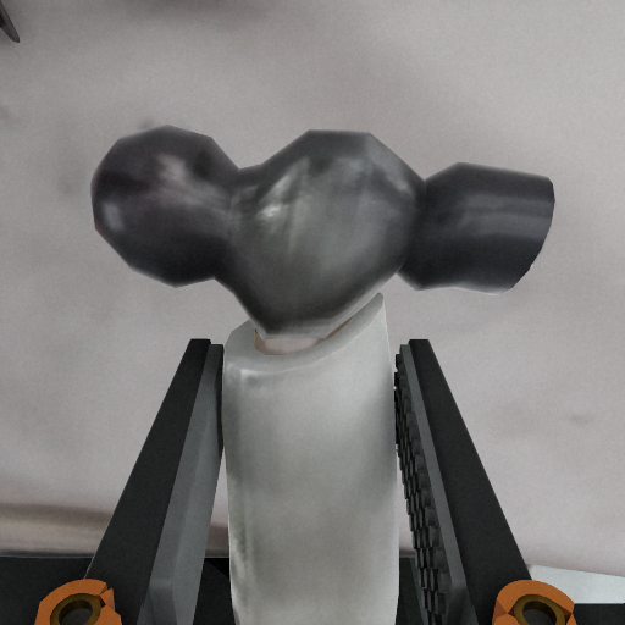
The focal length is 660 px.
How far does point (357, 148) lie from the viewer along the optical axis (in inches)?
4.74

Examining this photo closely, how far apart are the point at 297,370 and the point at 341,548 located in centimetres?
4.1

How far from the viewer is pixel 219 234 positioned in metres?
0.117

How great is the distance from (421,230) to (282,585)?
3.11 inches

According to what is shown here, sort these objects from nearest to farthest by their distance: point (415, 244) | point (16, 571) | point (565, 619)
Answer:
point (565, 619) → point (415, 244) → point (16, 571)

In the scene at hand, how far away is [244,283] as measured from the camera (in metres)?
0.120

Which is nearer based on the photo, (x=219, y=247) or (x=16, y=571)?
(x=219, y=247)

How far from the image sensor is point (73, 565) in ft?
2.245

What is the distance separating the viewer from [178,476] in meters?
0.109

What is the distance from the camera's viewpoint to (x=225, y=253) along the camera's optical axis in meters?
0.119

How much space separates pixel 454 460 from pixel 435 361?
0.098 ft

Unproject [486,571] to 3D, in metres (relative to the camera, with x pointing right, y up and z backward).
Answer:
(0.024, -0.036, -0.091)

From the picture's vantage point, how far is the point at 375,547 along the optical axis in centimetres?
14.0

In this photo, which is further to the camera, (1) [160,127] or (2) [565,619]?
(1) [160,127]

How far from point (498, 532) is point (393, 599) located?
0.063 meters

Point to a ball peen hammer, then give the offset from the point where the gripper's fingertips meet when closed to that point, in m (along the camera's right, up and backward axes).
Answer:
(154, 209), offset (-0.026, 0.033, 0.038)

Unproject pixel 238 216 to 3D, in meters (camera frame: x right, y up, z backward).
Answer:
(-0.013, 0.017, -0.118)

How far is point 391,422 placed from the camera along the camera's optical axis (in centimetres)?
13.9
